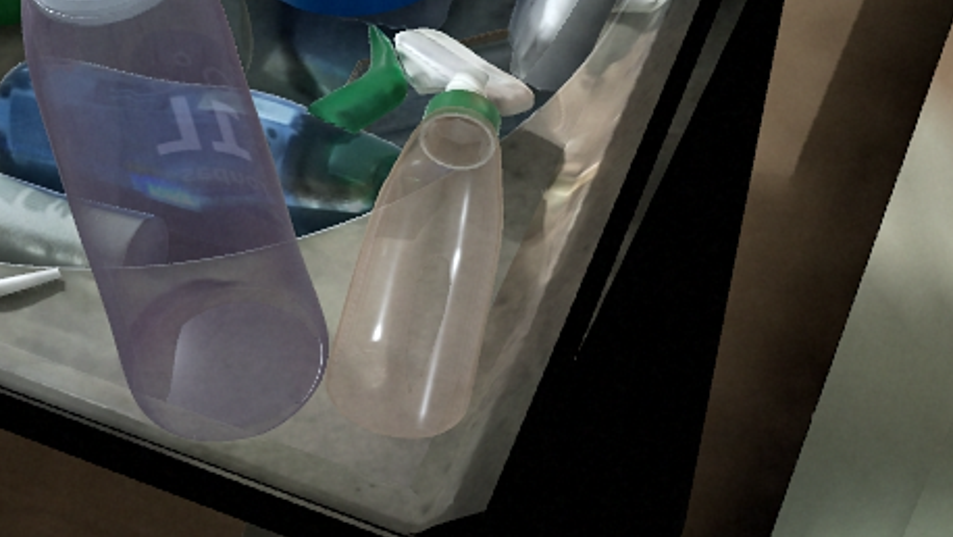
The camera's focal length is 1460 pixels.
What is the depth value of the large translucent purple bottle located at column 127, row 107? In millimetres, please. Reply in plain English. 483 millimetres, roughly.
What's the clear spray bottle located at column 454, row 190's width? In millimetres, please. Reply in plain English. Looks like 59 millimetres.
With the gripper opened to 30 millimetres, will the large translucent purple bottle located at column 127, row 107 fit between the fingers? No.
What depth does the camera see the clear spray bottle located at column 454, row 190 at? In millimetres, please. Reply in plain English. Depth: 629 millimetres.
